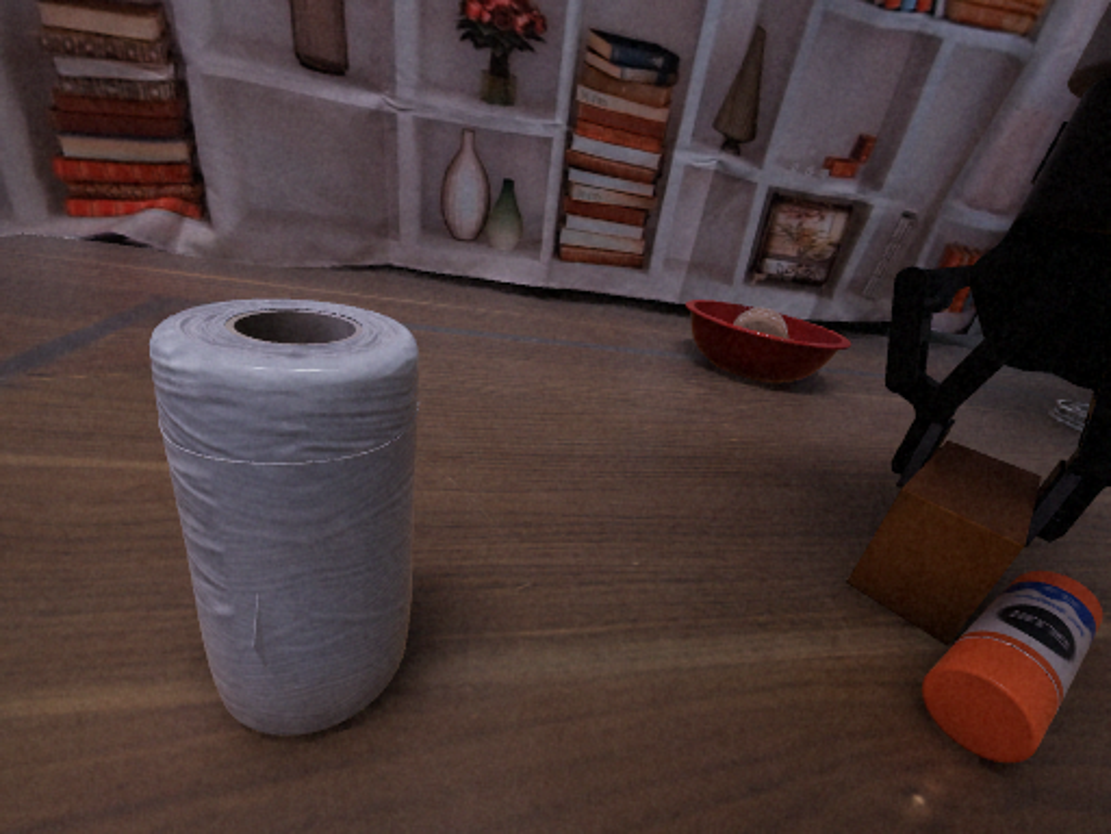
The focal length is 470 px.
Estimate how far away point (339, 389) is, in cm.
8.3
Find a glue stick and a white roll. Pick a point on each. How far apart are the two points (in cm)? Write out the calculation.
Glue stick: pixel (1033, 620), depth ≈ 16.7 cm
White roll: pixel (239, 385), depth ≈ 7.6 cm
Gap across the image ≈ 23.6 cm
Depth gap = 16.7 - 7.6 = 9.1 cm
Straight-line distance = sqrt(gap across the image^2 + depth gap^2) = sqrt(23.6^2 + 9.1^2) = 25.3 cm
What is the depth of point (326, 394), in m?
0.081
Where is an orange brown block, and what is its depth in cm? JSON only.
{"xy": [979, 509], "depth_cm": 18.3}
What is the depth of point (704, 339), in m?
0.476
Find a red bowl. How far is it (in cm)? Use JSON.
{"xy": [712, 331], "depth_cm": 45.9}
